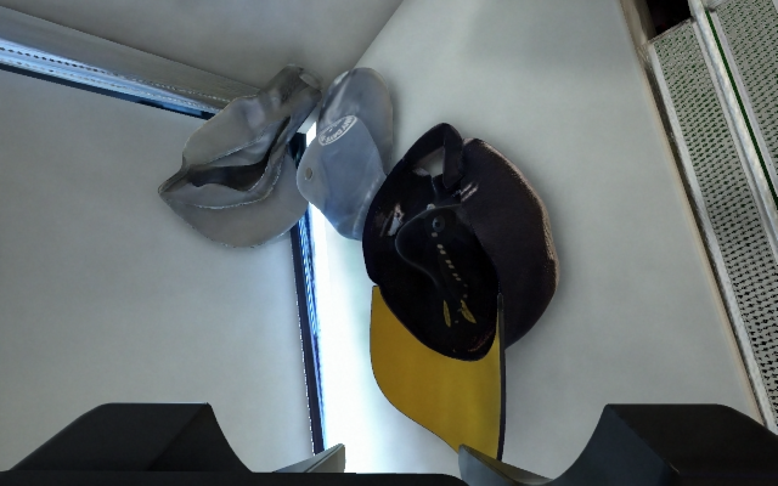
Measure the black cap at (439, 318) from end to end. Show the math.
Physical size ≈ 25.6 cm
Opposite edges: (408, 417), (494, 148)
Size in pixels = sqrt((494 - 408)^2 + (417 - 148)^2) = 282 px
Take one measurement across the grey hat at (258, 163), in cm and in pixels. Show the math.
Physical size ≈ 24.4 cm
Opposite edges: (194, 228), (313, 109)
Size in pixels = sqrt((313 - 194)^2 + (228 - 109)^2) = 168 px
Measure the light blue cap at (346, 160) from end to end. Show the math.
Physical size ≈ 18.9 cm
Opposite edges: (325, 217), (379, 74)
Size in pixels = sqrt((379 - 325)^2 + (217 - 74)^2) = 153 px
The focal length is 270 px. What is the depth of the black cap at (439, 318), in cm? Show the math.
Depth = focal length * physical size / size in pixels = 270 * 25.6 / 282 = 24.5 cm
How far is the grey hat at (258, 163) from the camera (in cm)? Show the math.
Depth = focal length * physical size / size in pixels = 270 * 24.4 / 168 = 39.2 cm
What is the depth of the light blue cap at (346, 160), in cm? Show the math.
Depth = focal length * physical size / size in pixels = 270 * 18.9 / 153 = 33.4 cm
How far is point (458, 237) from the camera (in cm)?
21.0
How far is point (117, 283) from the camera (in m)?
0.330
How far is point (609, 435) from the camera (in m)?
0.042
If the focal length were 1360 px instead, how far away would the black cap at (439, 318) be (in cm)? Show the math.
Depth = focal length * physical size / size in pixels = 1360 * 25.6 / 282 = 123.5 cm
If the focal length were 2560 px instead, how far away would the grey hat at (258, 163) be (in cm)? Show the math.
Depth = focal length * physical size / size in pixels = 2560 * 24.4 / 168 = 371.8 cm
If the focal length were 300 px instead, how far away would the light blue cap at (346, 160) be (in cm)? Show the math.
Depth = focal length * physical size / size in pixels = 300 * 18.9 / 153 = 37.1 cm
